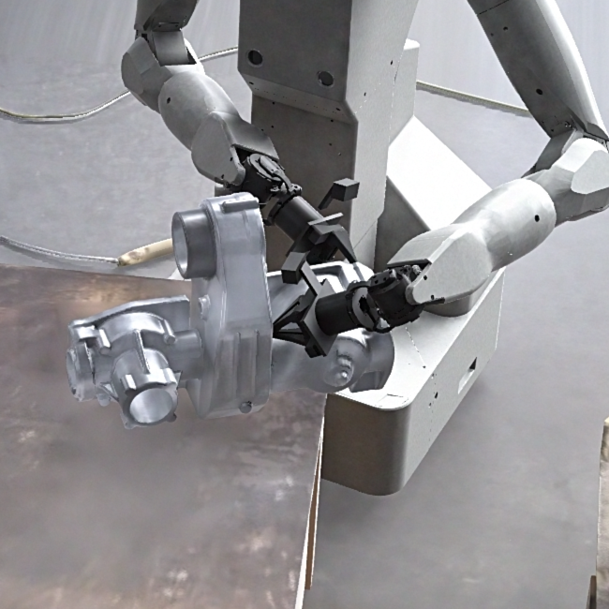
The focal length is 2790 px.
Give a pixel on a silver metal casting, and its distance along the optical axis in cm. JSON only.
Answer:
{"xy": [141, 343], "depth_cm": 398.3}

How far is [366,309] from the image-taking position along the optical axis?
154.93 inches

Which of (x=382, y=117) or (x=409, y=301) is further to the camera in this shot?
(x=382, y=117)

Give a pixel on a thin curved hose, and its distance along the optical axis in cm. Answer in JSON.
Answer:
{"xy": [60, 117], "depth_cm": 557.1}

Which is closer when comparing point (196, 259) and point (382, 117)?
point (196, 259)

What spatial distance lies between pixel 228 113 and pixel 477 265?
569 mm

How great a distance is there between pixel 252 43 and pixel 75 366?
0.628 meters

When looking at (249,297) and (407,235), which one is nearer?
(249,297)

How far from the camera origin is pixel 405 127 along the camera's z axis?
15.640 feet

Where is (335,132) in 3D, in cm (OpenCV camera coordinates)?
(4.9, -27.0, 439.6)

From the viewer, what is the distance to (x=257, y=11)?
167.51 inches

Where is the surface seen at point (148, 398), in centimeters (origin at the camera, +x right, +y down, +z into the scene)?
(-22.5, 13.6, 403.1)

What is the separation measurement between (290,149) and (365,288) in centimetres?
57.5

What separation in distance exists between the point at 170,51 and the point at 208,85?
0.151 metres

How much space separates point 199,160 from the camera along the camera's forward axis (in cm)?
427.5

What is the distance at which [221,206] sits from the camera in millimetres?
3959

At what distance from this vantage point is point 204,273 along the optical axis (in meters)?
3.972

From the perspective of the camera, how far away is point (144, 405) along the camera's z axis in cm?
402.1

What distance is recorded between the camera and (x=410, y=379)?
15.079 ft
